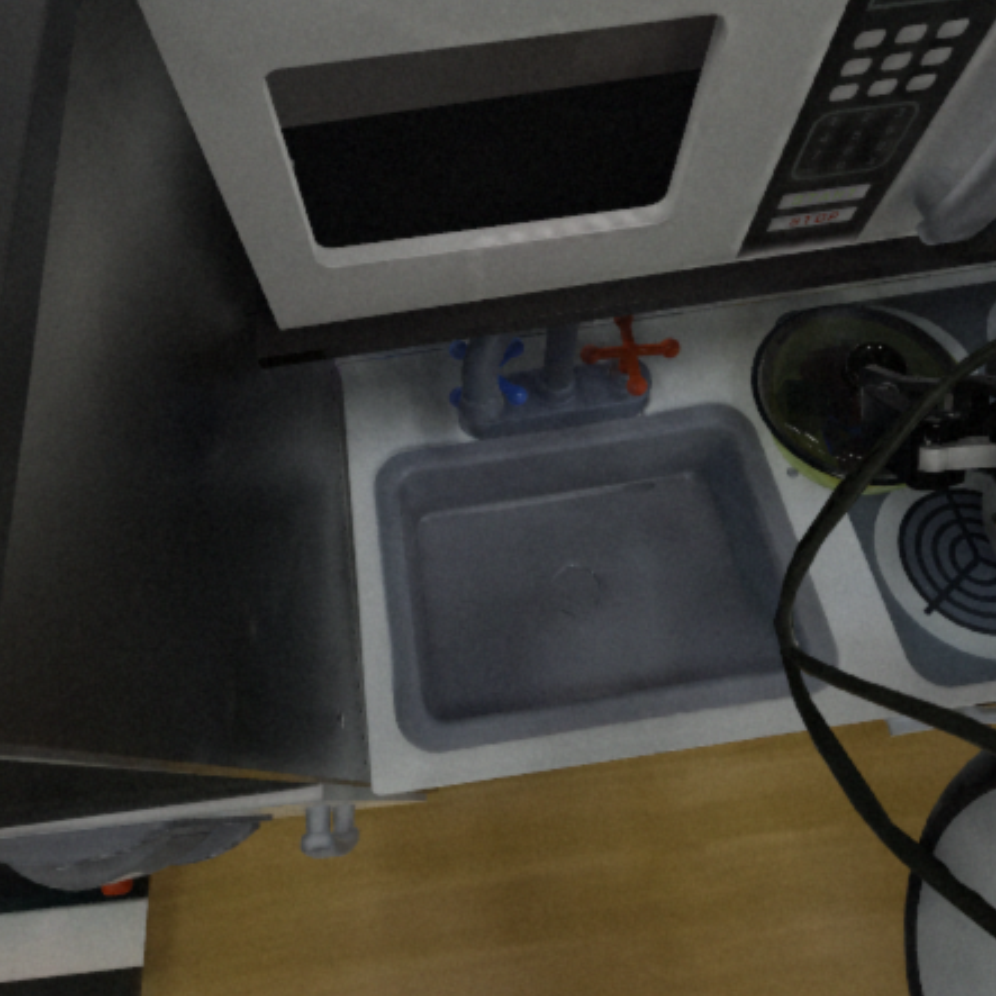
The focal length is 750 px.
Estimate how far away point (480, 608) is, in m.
0.52
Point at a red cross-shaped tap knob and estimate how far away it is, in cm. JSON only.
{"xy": [637, 385], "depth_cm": 44.4}
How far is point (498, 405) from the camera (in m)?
0.39
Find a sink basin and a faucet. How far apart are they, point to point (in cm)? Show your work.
Sink basin: at (515, 619), depth ≈ 51.5 cm
Faucet: at (477, 378), depth ≈ 36.3 cm
Difference across the image ≈ 16.3 cm
Depth difference = 51.5 - 36.3 = 15.2 cm
Distance = sqrt(difference across the image^2 + depth difference^2) = sqrt(16.3^2 + 15.2^2) = 22.3 cm
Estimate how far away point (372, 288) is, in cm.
28.5
